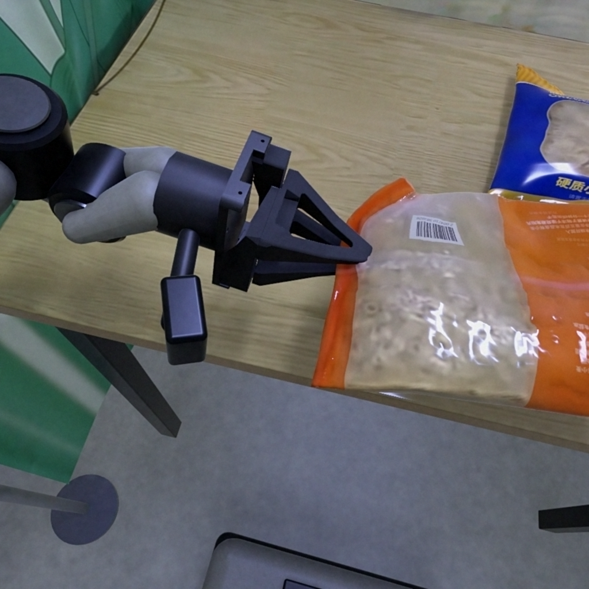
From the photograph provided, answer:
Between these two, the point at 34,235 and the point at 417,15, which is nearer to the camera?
the point at 34,235

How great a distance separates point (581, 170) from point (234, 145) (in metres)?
0.38

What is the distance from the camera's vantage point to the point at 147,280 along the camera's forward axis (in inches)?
17.43

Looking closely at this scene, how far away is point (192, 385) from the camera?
1.15 metres

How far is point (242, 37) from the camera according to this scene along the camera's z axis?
634 mm

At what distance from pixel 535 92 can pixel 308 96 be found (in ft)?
0.89

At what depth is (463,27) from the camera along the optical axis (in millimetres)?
672

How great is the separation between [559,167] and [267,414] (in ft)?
2.78

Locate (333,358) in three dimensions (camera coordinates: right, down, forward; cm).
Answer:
(2.4, 3.9, 28.1)

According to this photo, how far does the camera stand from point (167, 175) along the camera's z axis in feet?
0.94

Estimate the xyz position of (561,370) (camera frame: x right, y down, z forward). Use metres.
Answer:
(0.151, 0.043, 0.258)

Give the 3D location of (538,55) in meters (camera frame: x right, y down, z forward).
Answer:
(0.347, -0.340, 0.649)

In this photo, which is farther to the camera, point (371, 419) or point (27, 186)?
point (371, 419)

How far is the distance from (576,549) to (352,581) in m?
0.57

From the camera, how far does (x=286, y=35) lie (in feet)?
2.10

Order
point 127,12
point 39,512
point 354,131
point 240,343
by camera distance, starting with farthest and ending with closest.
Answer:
1. point 39,512
2. point 127,12
3. point 354,131
4. point 240,343

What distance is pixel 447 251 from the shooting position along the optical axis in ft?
0.98

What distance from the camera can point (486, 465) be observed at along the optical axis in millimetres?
1093

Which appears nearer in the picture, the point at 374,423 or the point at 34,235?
the point at 34,235

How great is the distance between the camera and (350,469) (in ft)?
3.52

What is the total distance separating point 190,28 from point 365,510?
0.99 meters

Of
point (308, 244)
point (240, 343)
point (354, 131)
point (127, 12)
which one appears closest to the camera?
point (308, 244)

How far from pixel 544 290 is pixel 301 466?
88.9 centimetres
